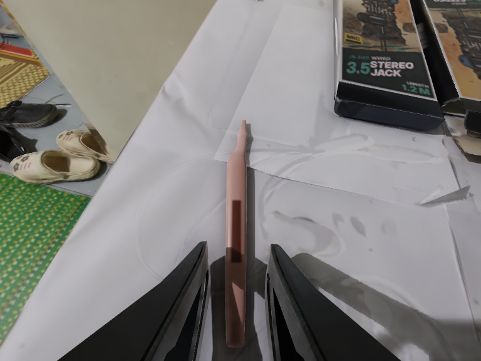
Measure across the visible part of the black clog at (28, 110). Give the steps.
Real span ≈ 11.7 cm
Opposite edges: (28, 102), (28, 127)
Span in the image = 127 - 102 = 25 px
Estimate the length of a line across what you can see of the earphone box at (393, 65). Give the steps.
Real span ≈ 7.0 cm
Opposite edges: (333, 66), (427, 65)
Span in the image = √((427 - 333)² + (66 - 65)²) = 94 px
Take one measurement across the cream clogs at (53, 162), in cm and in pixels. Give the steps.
Real span ≈ 13.4 cm
Opposite edges: (52, 149), (56, 182)
Span in the image = √((56 - 52)² + (182 - 149)²) = 33 px
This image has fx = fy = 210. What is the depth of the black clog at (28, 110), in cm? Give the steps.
Depth = focal length × real span / span in the image = 210 × 11.7 / 25 = 98.3 cm
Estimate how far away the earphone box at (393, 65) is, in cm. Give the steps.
Depth = focal length × real span / span in the image = 210 × 7.0 / 94 = 15.6 cm
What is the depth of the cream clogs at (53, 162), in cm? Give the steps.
Depth = focal length × real span / span in the image = 210 × 13.4 / 33 = 85.3 cm
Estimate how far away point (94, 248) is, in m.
0.109
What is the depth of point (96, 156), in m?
0.944
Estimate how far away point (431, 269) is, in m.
0.108
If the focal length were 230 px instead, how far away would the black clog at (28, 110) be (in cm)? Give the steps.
Depth = focal length × real span / span in the image = 230 × 11.7 / 25 = 107.6 cm
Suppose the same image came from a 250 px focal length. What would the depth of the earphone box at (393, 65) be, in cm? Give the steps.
Depth = focal length × real span / span in the image = 250 × 7.0 / 94 = 18.6 cm
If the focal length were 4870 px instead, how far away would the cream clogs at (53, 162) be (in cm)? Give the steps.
Depth = focal length × real span / span in the image = 4870 × 13.4 / 33 = 1977.5 cm
